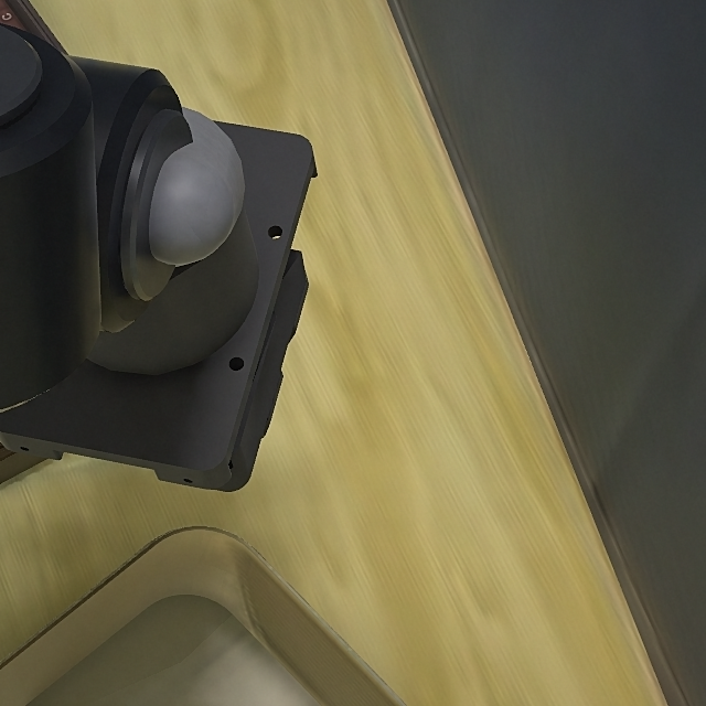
closer to camera (the spot at (45, 427) vs the spot at (212, 542)): the spot at (45, 427)
closer to camera (the spot at (178, 324) vs the spot at (105, 675)): the spot at (178, 324)
closer to camera (the spot at (6, 21) vs the spot at (114, 438)): the spot at (114, 438)
the spot at (35, 389) camera range: 40 cm
3D distance between the spot at (45, 427) and the spot at (178, 324): 5 cm
